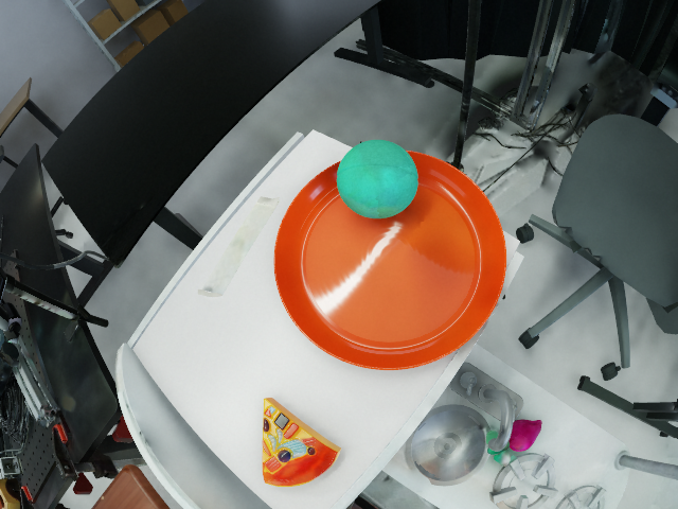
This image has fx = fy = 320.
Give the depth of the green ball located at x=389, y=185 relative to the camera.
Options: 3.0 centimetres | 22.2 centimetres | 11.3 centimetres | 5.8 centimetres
22.2 centimetres
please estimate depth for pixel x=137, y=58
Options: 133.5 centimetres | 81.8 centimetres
81.8 centimetres
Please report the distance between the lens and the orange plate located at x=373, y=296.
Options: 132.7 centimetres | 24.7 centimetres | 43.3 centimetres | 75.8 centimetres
24.7 centimetres
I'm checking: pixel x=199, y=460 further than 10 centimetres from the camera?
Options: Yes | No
Yes
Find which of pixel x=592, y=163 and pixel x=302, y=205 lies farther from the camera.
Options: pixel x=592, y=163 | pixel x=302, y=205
pixel x=592, y=163
